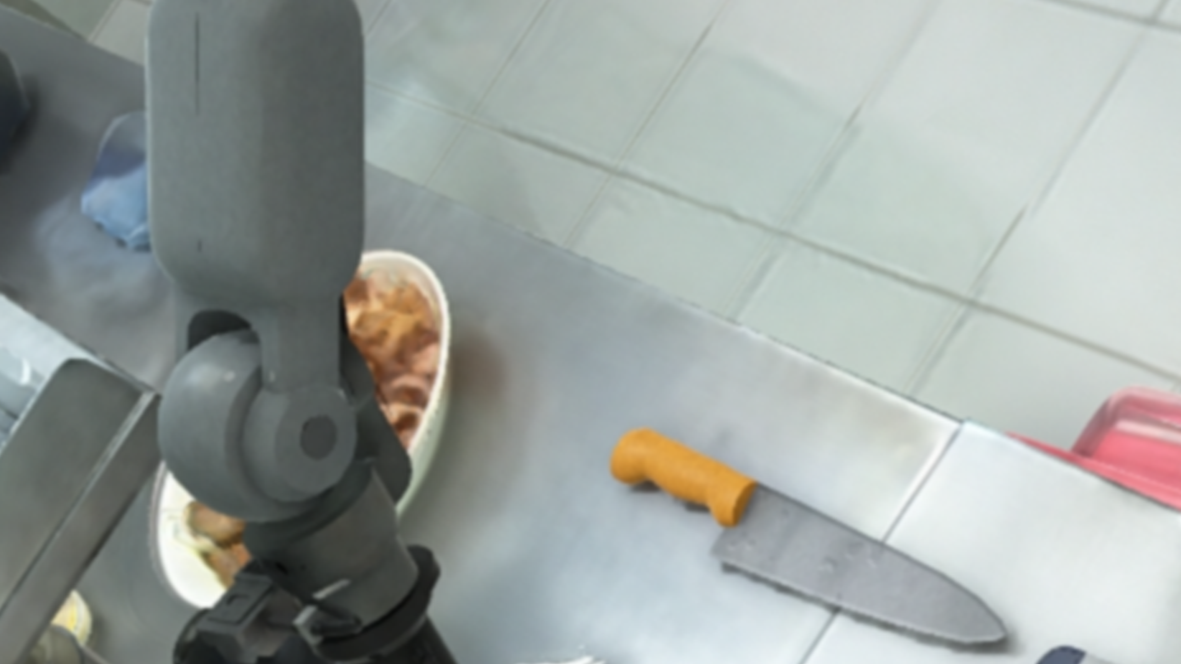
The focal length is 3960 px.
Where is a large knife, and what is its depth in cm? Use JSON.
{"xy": [782, 545], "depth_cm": 214.2}
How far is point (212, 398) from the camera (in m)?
1.918
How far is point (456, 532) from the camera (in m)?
2.392
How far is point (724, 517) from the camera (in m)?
2.183
